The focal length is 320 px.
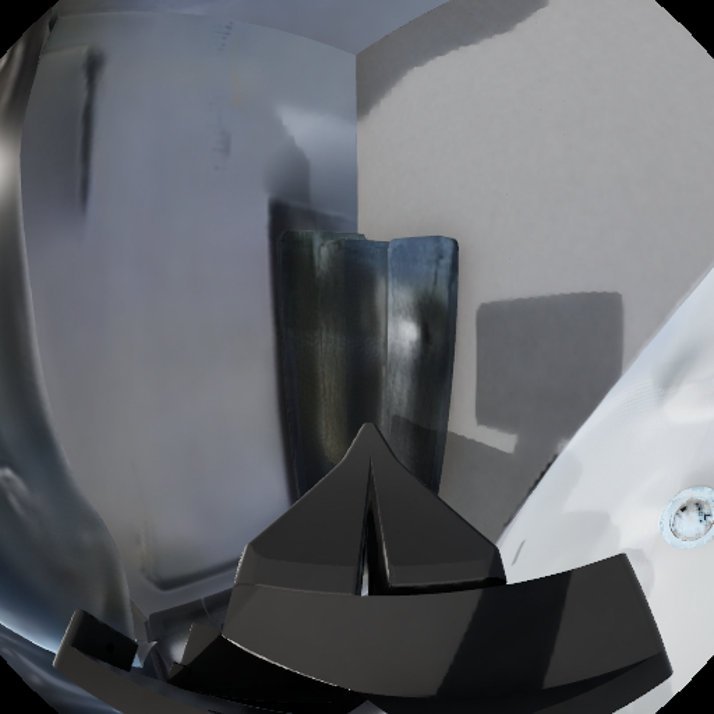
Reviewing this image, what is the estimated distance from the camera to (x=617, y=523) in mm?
167

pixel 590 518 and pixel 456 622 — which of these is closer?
pixel 456 622

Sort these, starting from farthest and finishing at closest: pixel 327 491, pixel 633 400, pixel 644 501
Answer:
pixel 644 501 > pixel 633 400 > pixel 327 491

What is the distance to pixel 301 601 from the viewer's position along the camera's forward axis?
3.6 cm

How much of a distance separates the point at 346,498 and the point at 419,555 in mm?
22

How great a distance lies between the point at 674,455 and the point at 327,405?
0.239 metres

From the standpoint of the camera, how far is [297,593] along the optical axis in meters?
0.037

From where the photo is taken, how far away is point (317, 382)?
0.145m

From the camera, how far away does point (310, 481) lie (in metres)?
0.155

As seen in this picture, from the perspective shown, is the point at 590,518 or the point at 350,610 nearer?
the point at 350,610

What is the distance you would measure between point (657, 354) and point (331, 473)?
0.141m

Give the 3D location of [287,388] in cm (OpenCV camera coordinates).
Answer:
(-3.1, 1.4, 14.0)

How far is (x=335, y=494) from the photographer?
63 millimetres

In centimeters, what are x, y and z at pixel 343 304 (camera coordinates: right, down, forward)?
(-0.5, -2.0, 12.2)

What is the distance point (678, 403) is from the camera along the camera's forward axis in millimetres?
123

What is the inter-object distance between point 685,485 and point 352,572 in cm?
26.6

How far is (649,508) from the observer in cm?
15.3
